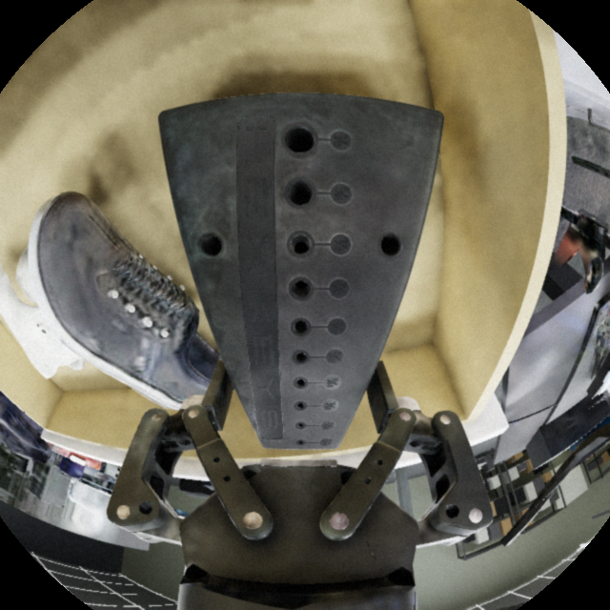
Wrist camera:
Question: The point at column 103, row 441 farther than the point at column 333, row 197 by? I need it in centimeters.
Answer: The depth of the point at column 103, row 441 exceeds that of the point at column 333, row 197 by 14.4 centimeters.

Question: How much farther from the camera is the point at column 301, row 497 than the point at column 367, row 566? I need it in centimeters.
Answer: Relative to the point at column 367, row 566, the point at column 301, row 497 is further back by 2.5 centimeters.

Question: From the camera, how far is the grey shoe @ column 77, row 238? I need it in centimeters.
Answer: From the lens, the grey shoe @ column 77, row 238 is about 11.5 centimeters away.

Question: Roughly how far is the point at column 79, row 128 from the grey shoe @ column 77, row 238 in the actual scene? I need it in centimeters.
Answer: The segment joining the point at column 79, row 128 and the grey shoe @ column 77, row 238 has a length of 9.7 centimeters.

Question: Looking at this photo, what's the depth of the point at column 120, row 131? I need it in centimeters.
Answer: The distance between the lens and the point at column 120, row 131 is 11.8 centimeters.

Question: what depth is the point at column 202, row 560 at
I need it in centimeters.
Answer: The point at column 202, row 560 is at a depth of 4.6 centimeters.

